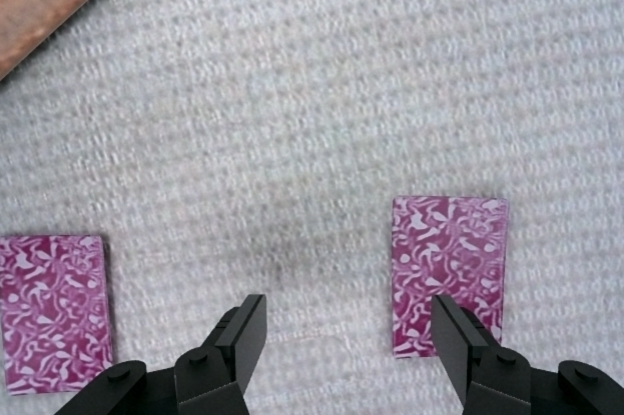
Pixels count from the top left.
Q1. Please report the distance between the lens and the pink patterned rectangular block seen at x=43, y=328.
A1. 161 millimeters

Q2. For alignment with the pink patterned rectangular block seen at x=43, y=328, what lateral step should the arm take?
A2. Left 163 millimeters

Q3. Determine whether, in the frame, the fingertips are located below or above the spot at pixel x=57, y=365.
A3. Above

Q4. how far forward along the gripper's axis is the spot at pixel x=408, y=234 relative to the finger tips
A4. 28 millimeters

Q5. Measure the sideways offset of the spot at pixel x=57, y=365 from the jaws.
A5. Left 157 millimeters

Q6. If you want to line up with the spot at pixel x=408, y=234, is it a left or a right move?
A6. Right

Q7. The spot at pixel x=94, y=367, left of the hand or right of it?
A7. Left

